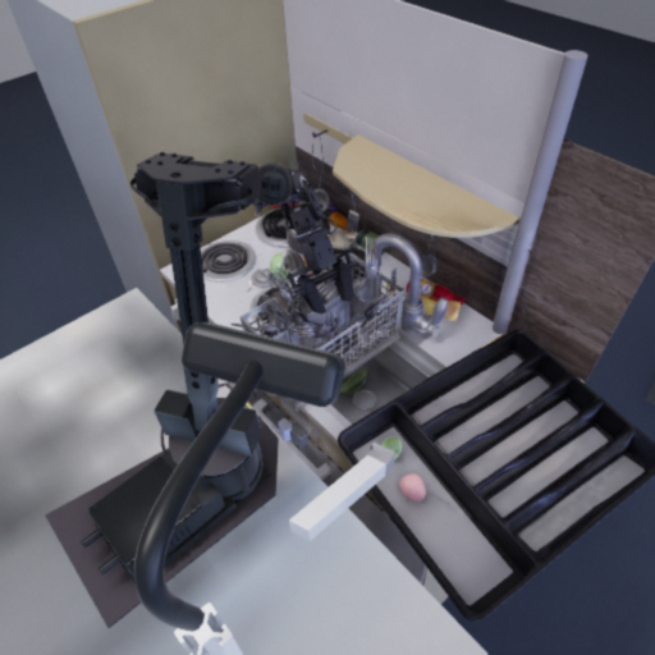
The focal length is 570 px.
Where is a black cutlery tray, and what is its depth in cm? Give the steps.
Pixel: (517, 500)
Endpoints: (439, 371), (571, 546)
Span in the image = √((571 - 439)² + (546 - 371)²) = 219 px
True span ≈ 30.7 cm
Depth = focal length · true span / span in the image = 570 · 30.7 / 219 = 79.9 cm
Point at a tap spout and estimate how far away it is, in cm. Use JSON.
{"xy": [401, 241], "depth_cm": 91.8}
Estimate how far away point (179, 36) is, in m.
0.938
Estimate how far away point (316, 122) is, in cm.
113.2
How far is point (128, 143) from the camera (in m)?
0.980
